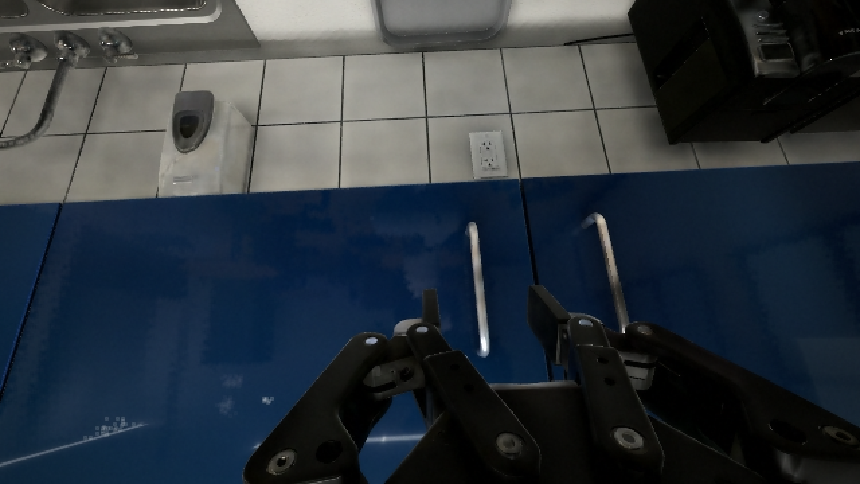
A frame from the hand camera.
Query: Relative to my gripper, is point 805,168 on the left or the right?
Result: right
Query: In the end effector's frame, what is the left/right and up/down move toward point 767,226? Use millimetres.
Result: right by 282 mm and up by 14 mm
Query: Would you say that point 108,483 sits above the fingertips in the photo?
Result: no
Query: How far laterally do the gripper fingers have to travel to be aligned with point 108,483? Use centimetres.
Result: left by 26.2 cm
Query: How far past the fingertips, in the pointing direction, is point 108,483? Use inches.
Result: 1.3 in
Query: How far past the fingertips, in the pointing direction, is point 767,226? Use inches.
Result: 4.8 in
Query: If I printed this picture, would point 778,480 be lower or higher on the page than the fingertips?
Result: lower
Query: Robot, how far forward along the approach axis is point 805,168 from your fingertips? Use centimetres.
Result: 15.1 cm
